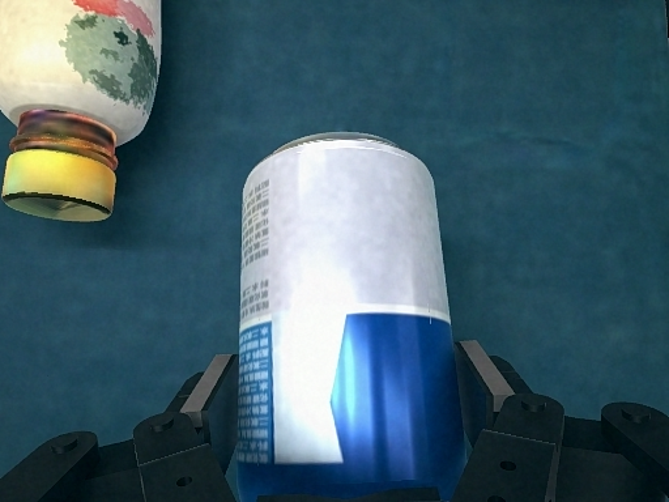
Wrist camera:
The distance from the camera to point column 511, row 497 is 7.1 cm.
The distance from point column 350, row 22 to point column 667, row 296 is 19.5 cm.
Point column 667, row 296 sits 21.4 cm from the camera.
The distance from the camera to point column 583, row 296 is 21.6 cm.
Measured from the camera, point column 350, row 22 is 24.8 cm away.
